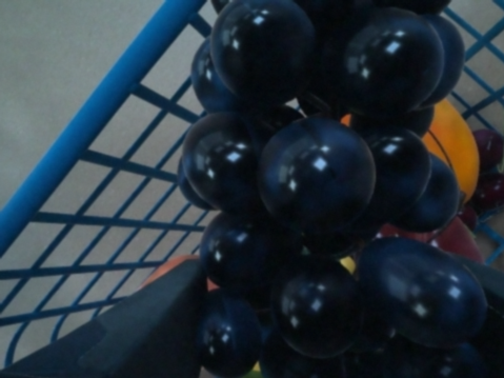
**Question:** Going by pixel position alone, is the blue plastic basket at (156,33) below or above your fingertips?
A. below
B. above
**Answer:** B.

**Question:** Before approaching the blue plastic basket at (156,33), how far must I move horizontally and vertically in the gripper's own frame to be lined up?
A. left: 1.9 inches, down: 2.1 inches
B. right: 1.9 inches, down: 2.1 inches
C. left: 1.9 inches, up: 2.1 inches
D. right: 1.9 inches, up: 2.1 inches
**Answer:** C.

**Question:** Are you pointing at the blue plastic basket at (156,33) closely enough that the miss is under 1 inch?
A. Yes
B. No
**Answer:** B.

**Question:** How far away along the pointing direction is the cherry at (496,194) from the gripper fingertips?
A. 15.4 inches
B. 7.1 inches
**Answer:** B.

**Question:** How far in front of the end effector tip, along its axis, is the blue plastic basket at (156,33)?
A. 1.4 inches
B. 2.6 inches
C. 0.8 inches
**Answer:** B.

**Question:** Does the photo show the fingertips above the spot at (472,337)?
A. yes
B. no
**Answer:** A.

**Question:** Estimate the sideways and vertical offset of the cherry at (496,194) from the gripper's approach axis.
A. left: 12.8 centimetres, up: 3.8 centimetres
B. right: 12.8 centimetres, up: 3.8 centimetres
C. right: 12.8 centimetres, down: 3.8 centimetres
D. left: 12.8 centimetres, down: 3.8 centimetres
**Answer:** C.

